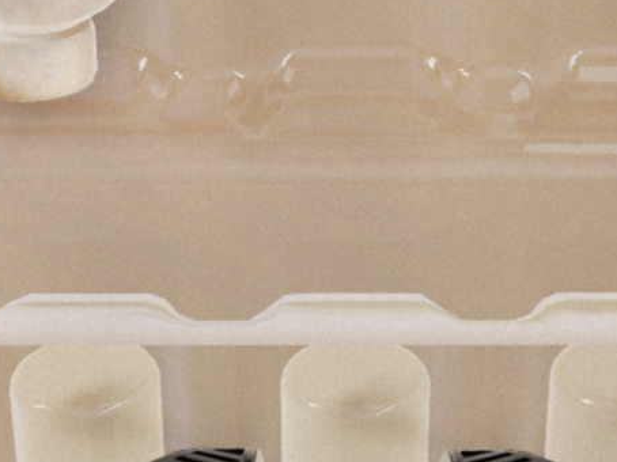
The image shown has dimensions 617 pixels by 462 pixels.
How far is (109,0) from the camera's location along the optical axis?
0.527ft

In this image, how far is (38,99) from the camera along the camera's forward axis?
0.165 m

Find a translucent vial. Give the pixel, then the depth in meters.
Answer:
(335, 417), 0.179 meters

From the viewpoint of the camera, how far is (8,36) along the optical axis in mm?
163

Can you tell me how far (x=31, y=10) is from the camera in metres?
0.154
